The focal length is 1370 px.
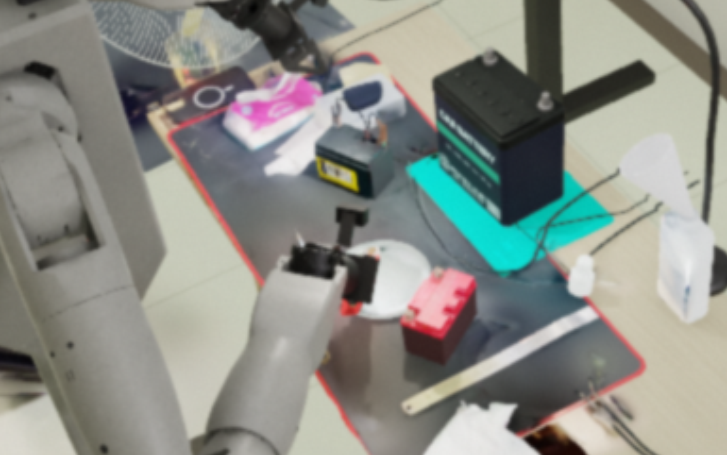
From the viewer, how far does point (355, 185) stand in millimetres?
2266

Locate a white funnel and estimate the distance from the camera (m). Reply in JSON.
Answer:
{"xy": [646, 168], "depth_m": 1.914}

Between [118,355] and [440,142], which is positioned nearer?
[118,355]

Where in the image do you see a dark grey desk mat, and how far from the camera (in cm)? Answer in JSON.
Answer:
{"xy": [218, 167], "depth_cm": 237.2}

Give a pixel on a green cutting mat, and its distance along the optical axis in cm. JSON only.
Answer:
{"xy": [510, 240], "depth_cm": 217.2}

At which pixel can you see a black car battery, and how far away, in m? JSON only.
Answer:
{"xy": [524, 167], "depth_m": 2.118}

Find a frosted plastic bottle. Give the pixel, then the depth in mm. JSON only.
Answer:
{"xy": [680, 255], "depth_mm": 1937}

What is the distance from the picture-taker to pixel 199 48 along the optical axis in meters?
2.807

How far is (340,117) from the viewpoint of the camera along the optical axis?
2.272 meters

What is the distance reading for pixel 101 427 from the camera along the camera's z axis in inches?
57.37

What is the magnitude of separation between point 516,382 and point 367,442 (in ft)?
0.767

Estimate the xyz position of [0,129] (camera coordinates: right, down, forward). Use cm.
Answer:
(-39.8, -10.8, 151.7)

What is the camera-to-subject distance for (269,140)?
239.8cm

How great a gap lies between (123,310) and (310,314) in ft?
1.022

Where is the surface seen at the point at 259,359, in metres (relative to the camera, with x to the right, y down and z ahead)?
(-0.125, 0.159, 1.660)

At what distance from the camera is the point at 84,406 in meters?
1.462

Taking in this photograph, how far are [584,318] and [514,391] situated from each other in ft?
0.555

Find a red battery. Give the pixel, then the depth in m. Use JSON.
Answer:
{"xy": [452, 318], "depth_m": 1.986}

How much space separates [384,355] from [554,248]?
33.0 cm

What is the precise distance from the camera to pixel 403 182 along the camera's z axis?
2295 mm

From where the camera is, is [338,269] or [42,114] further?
[338,269]

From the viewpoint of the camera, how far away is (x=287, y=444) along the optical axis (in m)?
1.618

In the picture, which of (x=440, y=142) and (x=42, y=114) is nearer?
(x=42, y=114)
